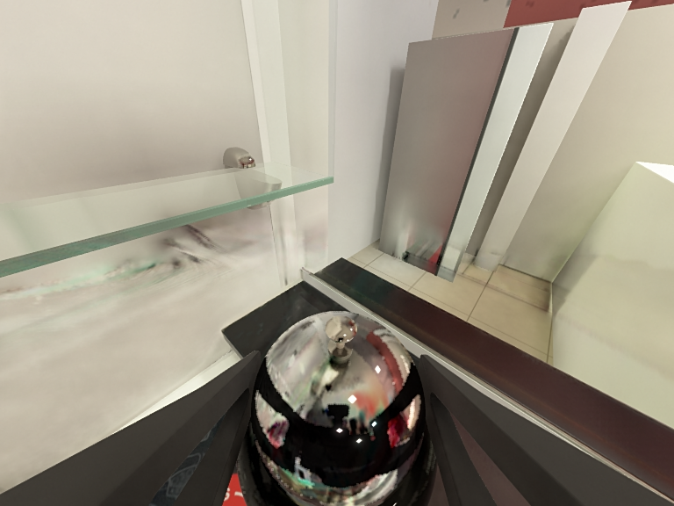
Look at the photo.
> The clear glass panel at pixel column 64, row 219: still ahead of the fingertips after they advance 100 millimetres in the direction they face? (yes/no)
No
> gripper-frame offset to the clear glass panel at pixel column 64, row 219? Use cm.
left: 16.3; up: 5.8; forward: 4.8
